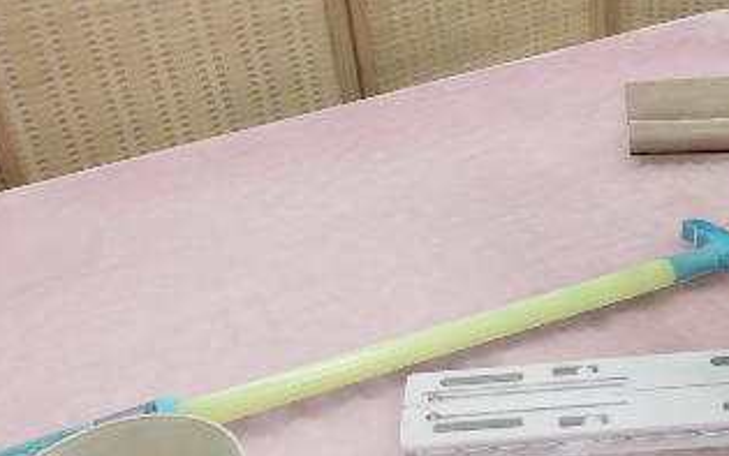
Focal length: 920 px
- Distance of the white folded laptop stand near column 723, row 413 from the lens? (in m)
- Around 0.430 m.
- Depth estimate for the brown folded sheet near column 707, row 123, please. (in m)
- Around 0.741 m.
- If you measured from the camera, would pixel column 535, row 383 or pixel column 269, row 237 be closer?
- Pixel column 535, row 383.
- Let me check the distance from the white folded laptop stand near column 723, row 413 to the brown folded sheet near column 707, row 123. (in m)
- Around 0.374 m.
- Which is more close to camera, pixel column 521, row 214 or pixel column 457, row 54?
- Pixel column 521, row 214.
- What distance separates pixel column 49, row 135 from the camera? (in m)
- Around 1.205 m.
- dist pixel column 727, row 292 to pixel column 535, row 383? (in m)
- Around 0.162 m.
